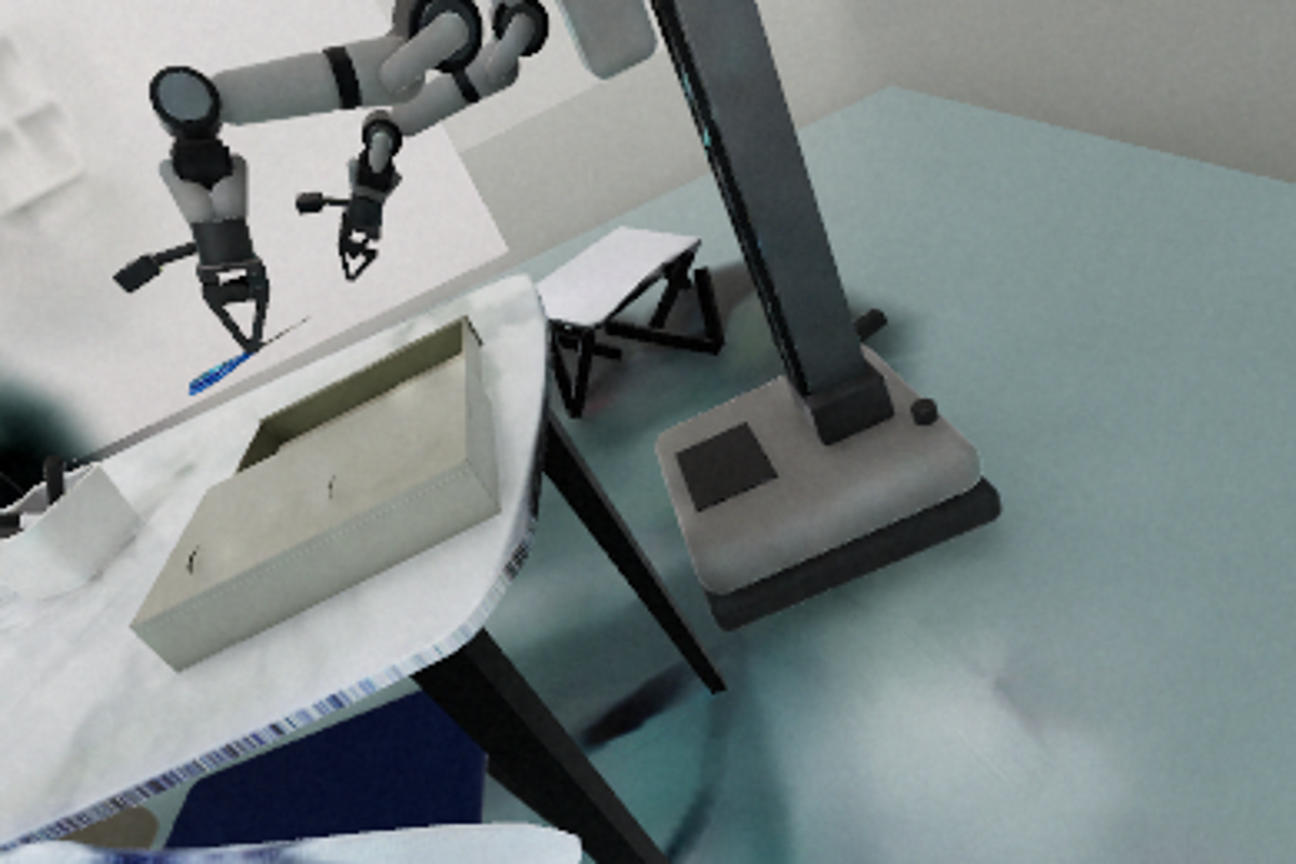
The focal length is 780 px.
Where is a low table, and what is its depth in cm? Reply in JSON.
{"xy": [606, 280], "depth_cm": 226.1}
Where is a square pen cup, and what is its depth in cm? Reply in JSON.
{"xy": [61, 549], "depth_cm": 69.9}
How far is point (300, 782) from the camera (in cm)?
81.4
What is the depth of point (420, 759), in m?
0.77
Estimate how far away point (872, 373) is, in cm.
127.1
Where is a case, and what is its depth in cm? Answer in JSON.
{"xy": [403, 433], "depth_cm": 55.8}
